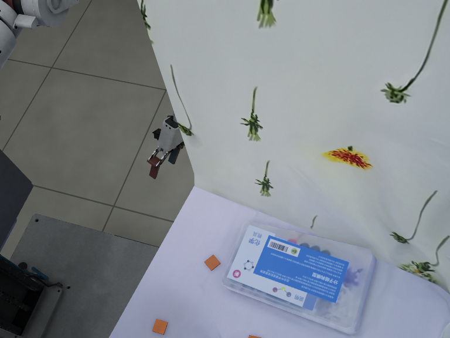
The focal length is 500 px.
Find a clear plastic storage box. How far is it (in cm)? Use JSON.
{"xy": [323, 292], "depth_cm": 97.2}
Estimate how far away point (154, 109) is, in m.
2.22
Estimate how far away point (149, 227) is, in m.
1.95
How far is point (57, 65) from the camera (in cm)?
241.3
